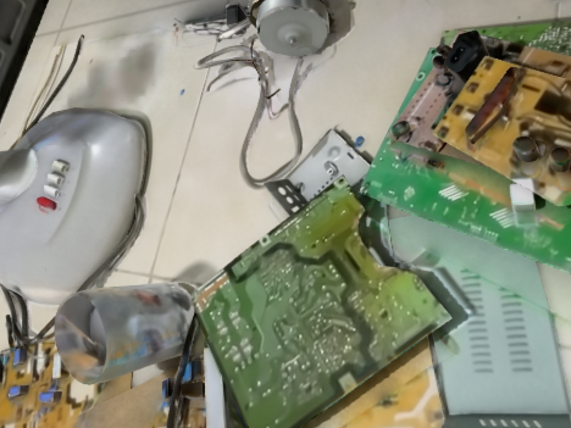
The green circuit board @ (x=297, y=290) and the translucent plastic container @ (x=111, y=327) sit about 19.0 centimeters from each other.
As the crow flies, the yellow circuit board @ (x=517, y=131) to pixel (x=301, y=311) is 25.7 centimeters.
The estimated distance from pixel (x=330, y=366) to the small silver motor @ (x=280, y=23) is 40.0 centimeters.
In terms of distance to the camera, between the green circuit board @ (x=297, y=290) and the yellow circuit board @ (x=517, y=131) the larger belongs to the green circuit board.
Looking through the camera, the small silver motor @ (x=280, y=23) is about 54.1 centimeters away.
